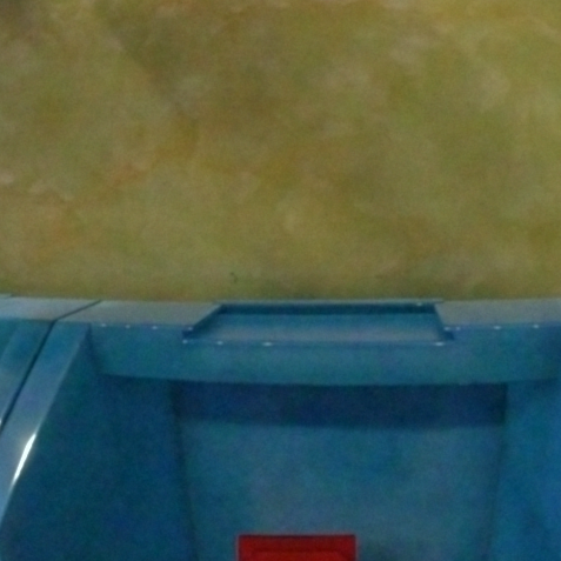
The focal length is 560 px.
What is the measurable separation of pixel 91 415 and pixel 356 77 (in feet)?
0.45

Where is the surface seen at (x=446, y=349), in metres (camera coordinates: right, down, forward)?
(0.042, 0.018, 0.136)

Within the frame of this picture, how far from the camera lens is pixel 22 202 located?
211 mm

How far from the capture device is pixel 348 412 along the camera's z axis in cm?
20.0

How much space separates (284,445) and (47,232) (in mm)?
125

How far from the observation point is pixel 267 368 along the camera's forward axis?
0.475 feet

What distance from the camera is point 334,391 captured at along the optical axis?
199 mm

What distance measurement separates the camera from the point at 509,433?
0.591 feet

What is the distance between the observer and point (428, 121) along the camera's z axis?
0.18 meters

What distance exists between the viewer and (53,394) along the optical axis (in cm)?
13.4

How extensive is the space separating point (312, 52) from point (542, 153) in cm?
8.7

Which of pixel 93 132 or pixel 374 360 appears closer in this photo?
pixel 374 360

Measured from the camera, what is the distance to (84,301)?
0.594 ft

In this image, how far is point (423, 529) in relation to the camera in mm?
205

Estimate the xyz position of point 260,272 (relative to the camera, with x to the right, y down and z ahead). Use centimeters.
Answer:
(-0.7, -0.3, 19.8)

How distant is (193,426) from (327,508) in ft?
0.20

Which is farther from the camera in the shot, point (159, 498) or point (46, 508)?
point (159, 498)

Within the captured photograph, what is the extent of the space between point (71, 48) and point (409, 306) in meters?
0.16

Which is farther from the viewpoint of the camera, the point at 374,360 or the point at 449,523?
the point at 449,523

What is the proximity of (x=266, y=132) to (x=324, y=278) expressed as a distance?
0.179ft

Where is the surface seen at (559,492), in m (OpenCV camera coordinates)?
(0.071, 0.056, 0.124)
